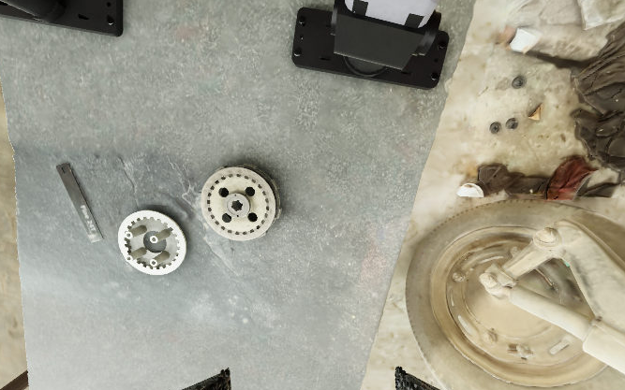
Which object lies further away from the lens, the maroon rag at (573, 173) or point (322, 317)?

maroon rag at (573, 173)

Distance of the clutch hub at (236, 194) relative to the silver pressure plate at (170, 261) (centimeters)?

18.1

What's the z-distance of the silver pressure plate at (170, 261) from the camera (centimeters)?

39.4

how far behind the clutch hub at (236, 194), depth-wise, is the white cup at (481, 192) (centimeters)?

21.5

